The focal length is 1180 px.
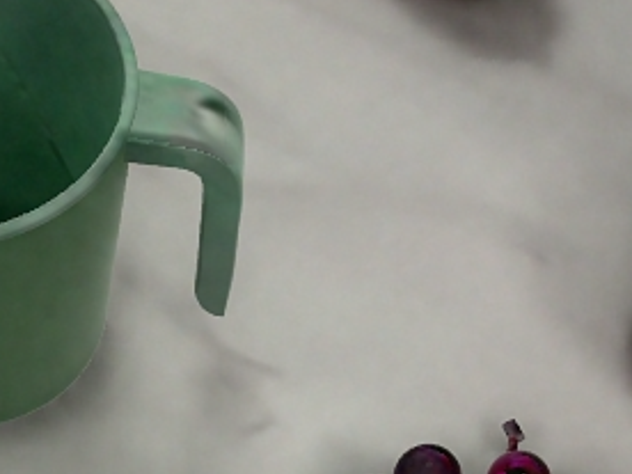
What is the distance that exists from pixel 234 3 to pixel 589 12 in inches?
5.35

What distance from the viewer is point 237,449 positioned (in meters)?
0.336

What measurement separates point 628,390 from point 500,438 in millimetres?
47

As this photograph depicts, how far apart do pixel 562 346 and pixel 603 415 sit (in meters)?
0.025

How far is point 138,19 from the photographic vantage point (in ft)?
1.359

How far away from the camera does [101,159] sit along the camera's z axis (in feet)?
0.808

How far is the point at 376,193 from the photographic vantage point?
0.392 metres

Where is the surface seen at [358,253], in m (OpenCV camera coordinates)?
(0.014, 0.005, 0.378)

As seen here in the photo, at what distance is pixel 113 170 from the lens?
0.824ft

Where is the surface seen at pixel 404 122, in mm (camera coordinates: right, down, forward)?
(31, -39, 409)

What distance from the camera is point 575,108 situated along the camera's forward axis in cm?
42.6

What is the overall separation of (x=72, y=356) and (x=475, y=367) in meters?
0.125

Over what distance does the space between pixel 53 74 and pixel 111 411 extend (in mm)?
97

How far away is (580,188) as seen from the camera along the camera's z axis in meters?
0.407

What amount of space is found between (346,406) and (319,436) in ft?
0.043

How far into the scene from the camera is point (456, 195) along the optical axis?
15.61 inches

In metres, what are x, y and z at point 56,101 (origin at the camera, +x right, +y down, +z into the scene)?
(-0.068, -0.035, 0.311)

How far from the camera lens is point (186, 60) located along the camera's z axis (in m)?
0.408
